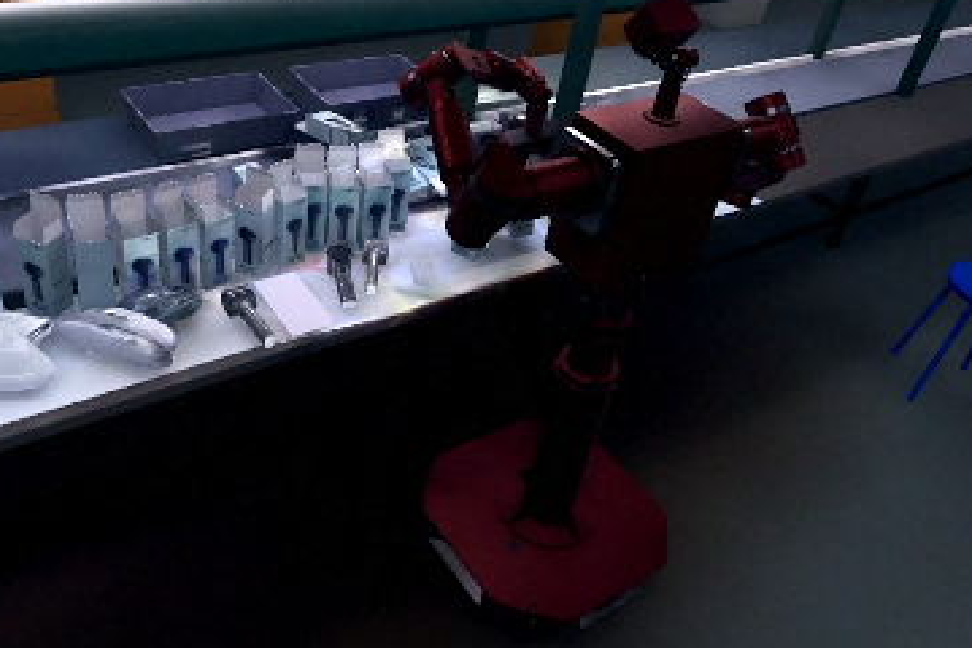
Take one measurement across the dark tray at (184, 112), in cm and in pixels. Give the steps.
Physical size: about 45.0 cm
Edge pixels: (132, 126), (293, 105)
Size in pixels = sqrt((293 - 132)^2 + (126 - 105)^2) = 162 px
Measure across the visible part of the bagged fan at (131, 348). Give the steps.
Physical size: about 23.9 cm
Edge pixels: (58, 324), (172, 362)
Size in pixels = sqrt((172 - 58)^2 + (362 - 324)^2) = 120 px
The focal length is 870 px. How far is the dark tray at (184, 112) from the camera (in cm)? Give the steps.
Depth = focal length * physical size / size in pixels = 870 * 45.0 / 162 = 241.7 cm
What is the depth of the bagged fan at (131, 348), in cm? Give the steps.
Depth = focal length * physical size / size in pixels = 870 * 23.9 / 120 = 173.3 cm
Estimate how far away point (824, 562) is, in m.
2.505
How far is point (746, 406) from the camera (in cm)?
301.9
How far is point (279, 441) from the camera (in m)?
2.605
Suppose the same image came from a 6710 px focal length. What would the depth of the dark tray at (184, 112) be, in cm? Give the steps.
Depth = focal length * physical size / size in pixels = 6710 * 45.0 / 162 = 1863.9 cm
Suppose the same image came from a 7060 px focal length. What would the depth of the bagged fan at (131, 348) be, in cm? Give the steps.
Depth = focal length * physical size / size in pixels = 7060 * 23.9 / 120 = 1406.1 cm
